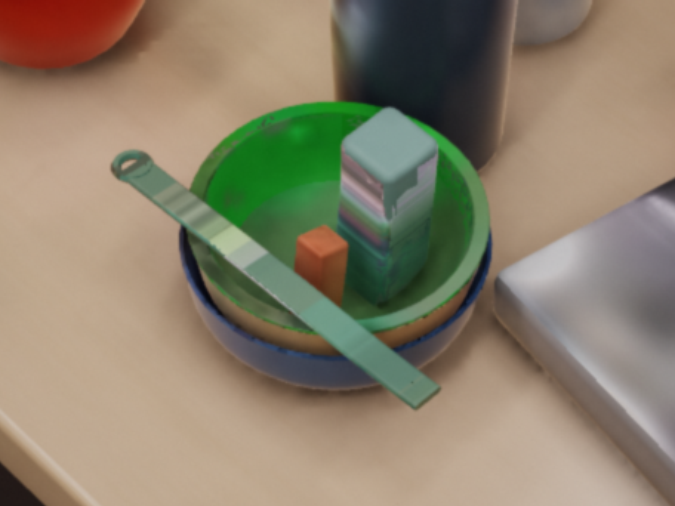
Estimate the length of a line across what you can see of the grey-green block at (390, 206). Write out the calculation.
Actual size ≈ 4.4 cm
Endpoints: (339, 203), (432, 209)
Size in the image = √((432 - 339)² + (209 - 203)²) = 93 px
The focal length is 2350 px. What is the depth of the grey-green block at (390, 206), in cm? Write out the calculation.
Depth = focal length × actual size / size in the image = 2350 × 4.4 / 93 = 111.2 cm
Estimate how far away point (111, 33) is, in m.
1.243
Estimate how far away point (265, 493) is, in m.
1.087
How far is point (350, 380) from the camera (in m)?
1.103
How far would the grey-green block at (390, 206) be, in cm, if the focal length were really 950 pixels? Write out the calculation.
Depth = focal length × actual size / size in the image = 950 × 4.4 / 93 = 44.9 cm
